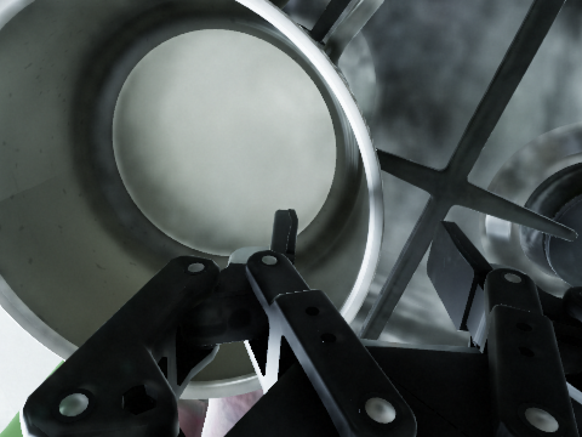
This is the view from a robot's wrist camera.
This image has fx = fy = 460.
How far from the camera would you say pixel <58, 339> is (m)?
approx. 0.205 m

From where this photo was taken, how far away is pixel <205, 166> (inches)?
approx. 10.5 in

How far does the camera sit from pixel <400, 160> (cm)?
approx. 25.7 cm

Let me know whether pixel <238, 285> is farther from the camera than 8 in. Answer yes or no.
no

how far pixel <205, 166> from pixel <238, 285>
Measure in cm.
approx. 15.7 cm

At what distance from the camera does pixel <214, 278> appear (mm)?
approx. 115 mm

